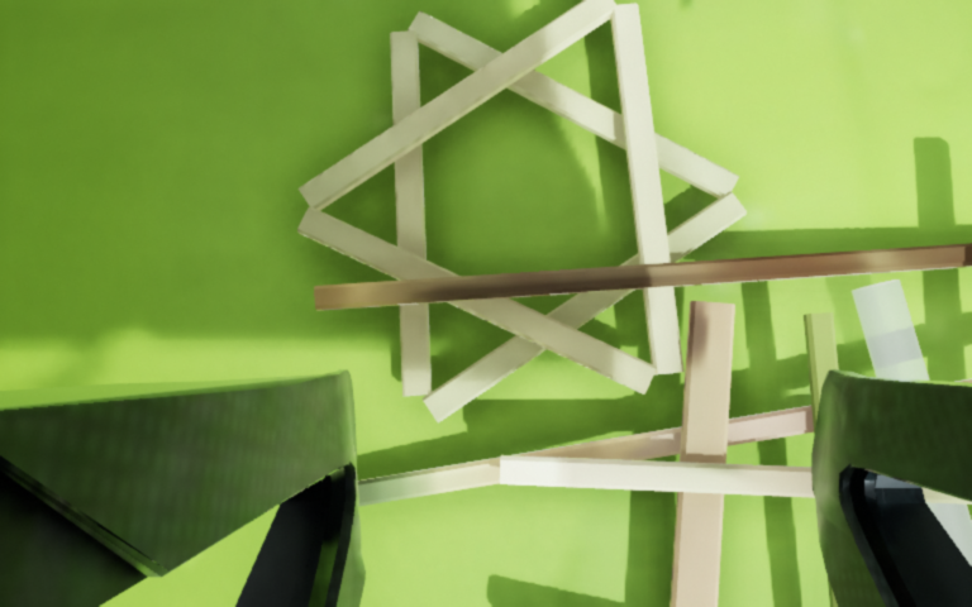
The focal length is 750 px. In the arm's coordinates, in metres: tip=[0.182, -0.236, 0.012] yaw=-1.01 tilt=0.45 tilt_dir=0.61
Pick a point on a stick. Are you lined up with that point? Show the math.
Stick: pixel (794, 486)
Spot straight below the gripper: (554, 422)
Gap right in the image ≈ 0.035 m
Gap up in the image ≈ -0.009 m
Image right, in the arm's axes = (cos(yaw), sin(yaw)) = (cos(-1.01), sin(-1.01)) = (0.532, -0.847)
Image up, in the arm's axes = (-sin(yaw), cos(yaw)) = (0.847, 0.532)
Move = gap right × image right + gap up × image up = 0.035 × (0.532, -0.847) + (-0.009) × (0.847, 0.532) = (0.011, -0.034) m
Goal = tip + move = (0.182, -0.236) + (0.011, -0.034) = (0.193, -0.270) m
Length of the move = √(0.011² + (-0.034)²) = 0.036 m
Lined up (within 0.02 m)? 0.036 ≥ 0.02, so no
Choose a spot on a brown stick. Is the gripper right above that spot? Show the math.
Brown stick: pixel (477, 287)
Spot straight below the gripper: (554, 422)
Gap right in the image ≈ -0.013 m
Gap up in the image ≈ 0.021 m
Image right, in the arm's axes = (cos(yaw), sin(yaw)) = (cos(-1.01), sin(-1.01)) = (0.532, -0.847)
Image up, in the arm's axes = (-sin(yaw), cos(yaw)) = (0.847, 0.532)
Move = gap right × image right + gap up × image up = -0.013 × (0.532, -0.847) + 0.021 × (0.847, 0.532) = (0.011, 0.022) m
Goal = tip + move = (0.182, -0.236) + (0.011, 0.022) = (0.193, -0.214) m
Length of the move = √(0.011² + 0.022²) = 0.025 m
Lined up (within 0.02 m)? 0.025 ≥ 0.02, so no
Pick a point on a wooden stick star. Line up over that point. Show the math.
Wooden stick star: pixel (709, 178)
Spot straight below the gripper: (554, 422)
Gap right in the image ≈ 0.027 m
Gap up in the image ≈ 0.041 m
Image right, in the arm's axes = (cos(yaw), sin(yaw)) = (cos(-1.01), sin(-1.01)) = (0.532, -0.847)
Image up, in the arm's axes = (-sin(yaw), cos(yaw)) = (0.847, 0.532)
Move = gap right × image right + gap up × image up = 0.027 × (0.532, -0.847) + 0.041 × (0.847, 0.532) = (0.049, -0.001) m
Goal = tip + move = (0.182, -0.236) + (0.049, -0.001) = (0.231, -0.237) m
Length of the move = √(0.049² + (-0.001)²) = 0.049 m
Lined up before the move (within 0.02 m)? 0.049 ≥ 0.02, so no
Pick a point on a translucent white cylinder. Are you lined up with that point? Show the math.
Translucent white cylinder: pixel (889, 350)
Spot straight below the gripper: (554, 422)
Gap right in the image ≈ 0.053 m
Gap up in the image ≈ 0.011 m
Image right, in the arm's axes = (cos(yaw), sin(yaw)) = (cos(-1.01), sin(-1.01)) = (0.532, -0.847)
Image up, in the arm's axes = (-sin(yaw), cos(yaw)) = (0.847, 0.532)
Move = gap right × image right + gap up × image up = 0.053 × (0.532, -0.847) + 0.011 × (0.847, 0.532) = (0.038, -0.039) m
Goal = tip + move = (0.182, -0.236) + (0.038, -0.039) = (0.220, -0.275) m
Length of the move = √(0.038² + (-0.039)²) = 0.054 m
Lined up (within 0.02 m)? 0.054 ≥ 0.02, so no
